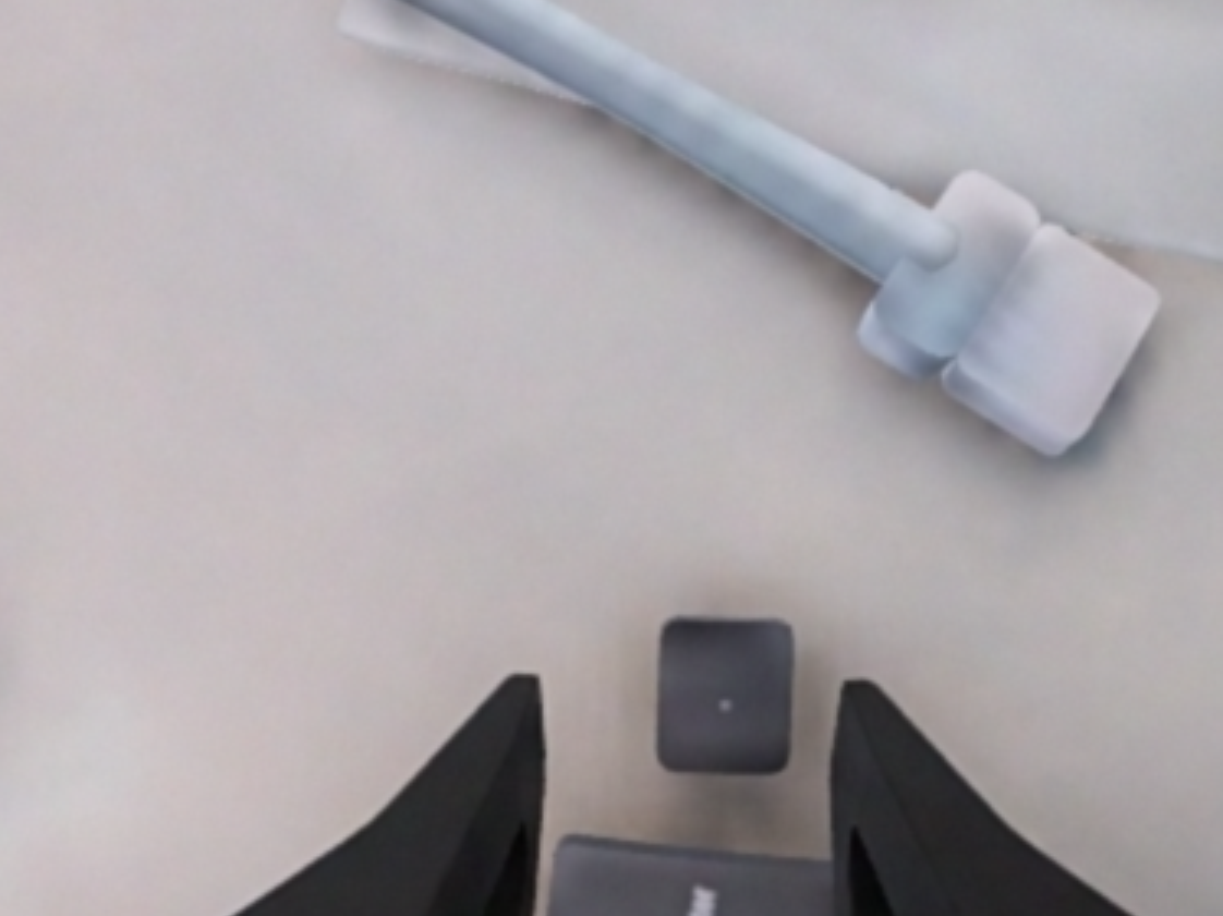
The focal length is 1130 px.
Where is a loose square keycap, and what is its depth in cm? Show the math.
Position in the image: (730, 662)
Edge pixels: (657, 692), (791, 697)
Span in pixels = √((791 − 657)² + (697 − 692)²) = 134 px
Physical span ≈ 1.5 cm
Depth = focal length × physical span / span in pixels = 1130 × 1.5 / 134 = 12.6 cm
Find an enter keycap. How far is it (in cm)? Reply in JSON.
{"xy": [619, 884], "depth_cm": 12.1}
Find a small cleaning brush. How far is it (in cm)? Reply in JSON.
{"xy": [992, 309], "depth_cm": 13.7}
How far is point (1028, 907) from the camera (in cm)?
6.1
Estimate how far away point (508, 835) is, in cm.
8.6
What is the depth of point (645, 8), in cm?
15.2
